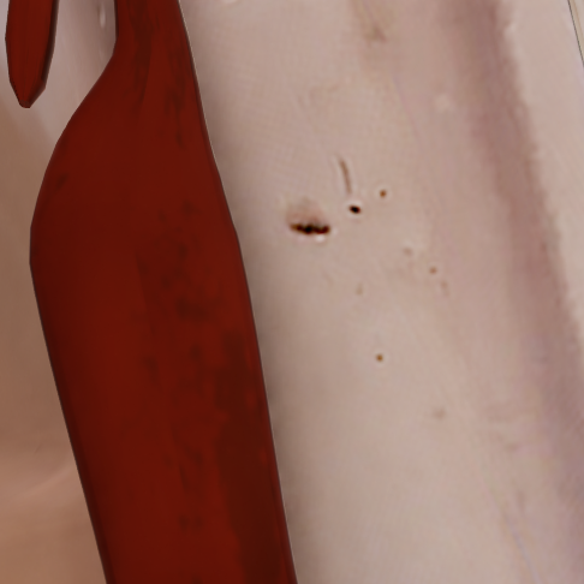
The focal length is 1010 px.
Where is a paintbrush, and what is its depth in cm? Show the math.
Location: (201, 386)
Edges: (54, 380), (258, 337)
Size in pixels = √((258 − 54)² + (380 − 337)²) = 208 px
Physical size ≈ 2.5 cm
Depth = focal length × physical size / size in pixels = 1010 × 2.5 / 208 = 12.1 cm
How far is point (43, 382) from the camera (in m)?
0.29
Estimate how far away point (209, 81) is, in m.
0.16
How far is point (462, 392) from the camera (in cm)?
14.9
